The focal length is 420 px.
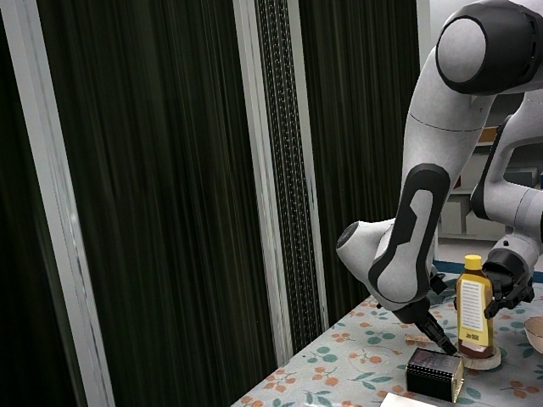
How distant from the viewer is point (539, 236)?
91.4 cm

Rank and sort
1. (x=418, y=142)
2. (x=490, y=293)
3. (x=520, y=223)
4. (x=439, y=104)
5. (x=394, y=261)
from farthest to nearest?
(x=520, y=223), (x=490, y=293), (x=394, y=261), (x=418, y=142), (x=439, y=104)

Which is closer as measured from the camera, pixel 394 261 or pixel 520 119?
pixel 394 261

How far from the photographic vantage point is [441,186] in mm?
601

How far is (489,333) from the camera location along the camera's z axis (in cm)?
84.8

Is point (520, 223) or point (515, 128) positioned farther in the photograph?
point (520, 223)

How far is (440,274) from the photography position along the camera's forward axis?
131.1 centimetres

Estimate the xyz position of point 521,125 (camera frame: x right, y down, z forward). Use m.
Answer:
(0.501, -0.156, 0.837)

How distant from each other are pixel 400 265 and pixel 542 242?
1.531ft

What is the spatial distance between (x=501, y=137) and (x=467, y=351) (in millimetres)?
454

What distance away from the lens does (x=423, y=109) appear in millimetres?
596

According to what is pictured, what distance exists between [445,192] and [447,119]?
4.03 inches

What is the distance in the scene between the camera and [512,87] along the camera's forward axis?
1.482ft

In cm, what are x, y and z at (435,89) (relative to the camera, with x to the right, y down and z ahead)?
(22.6, -15.7, 57.4)

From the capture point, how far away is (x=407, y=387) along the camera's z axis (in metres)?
0.784

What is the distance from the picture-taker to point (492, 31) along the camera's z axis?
0.425 meters

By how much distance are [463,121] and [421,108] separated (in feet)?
0.196
